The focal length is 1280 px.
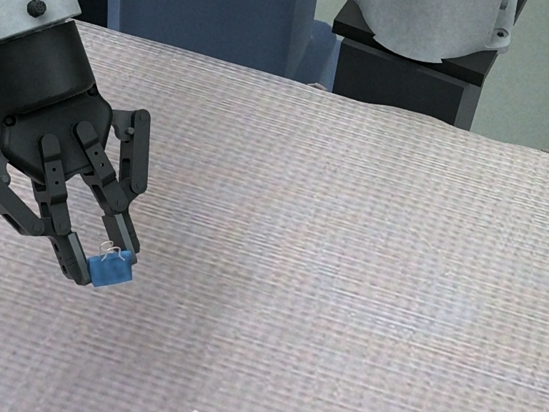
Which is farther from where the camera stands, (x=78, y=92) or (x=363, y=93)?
(x=363, y=93)

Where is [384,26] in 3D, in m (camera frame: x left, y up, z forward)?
(-0.115, 0.187, 1.343)

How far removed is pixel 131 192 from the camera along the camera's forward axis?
0.90m

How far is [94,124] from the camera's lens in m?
0.88

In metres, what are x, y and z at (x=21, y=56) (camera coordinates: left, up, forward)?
(0.164, 0.097, 0.834)

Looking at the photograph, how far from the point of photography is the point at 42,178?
0.87 meters

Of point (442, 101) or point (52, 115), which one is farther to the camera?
point (442, 101)

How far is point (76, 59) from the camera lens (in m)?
0.85

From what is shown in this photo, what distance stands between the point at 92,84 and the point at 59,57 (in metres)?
0.04

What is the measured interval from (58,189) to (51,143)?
3.2 centimetres

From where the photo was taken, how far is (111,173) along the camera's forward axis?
882 mm

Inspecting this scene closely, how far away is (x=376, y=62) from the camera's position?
1366mm

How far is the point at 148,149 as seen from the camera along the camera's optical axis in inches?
35.48

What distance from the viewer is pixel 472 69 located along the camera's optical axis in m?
1.33

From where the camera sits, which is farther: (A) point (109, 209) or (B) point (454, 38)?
(B) point (454, 38)

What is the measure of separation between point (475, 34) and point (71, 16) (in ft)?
1.96

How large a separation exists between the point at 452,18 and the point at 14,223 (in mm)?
603

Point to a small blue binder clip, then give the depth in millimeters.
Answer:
(102, 272), 880 millimeters
